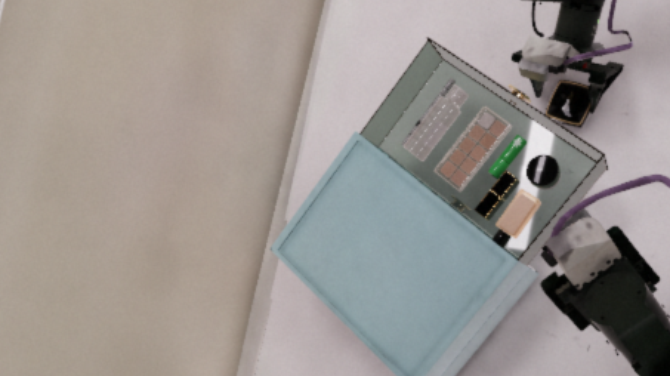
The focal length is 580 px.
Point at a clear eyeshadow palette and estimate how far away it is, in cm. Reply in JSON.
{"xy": [481, 141], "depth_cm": 87.5}
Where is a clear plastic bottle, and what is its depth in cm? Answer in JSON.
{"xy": [432, 133], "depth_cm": 88.4}
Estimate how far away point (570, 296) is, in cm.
61.8
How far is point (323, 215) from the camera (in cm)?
90.0
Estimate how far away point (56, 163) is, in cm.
72.8
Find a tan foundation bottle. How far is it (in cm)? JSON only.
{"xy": [512, 219], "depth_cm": 83.1}
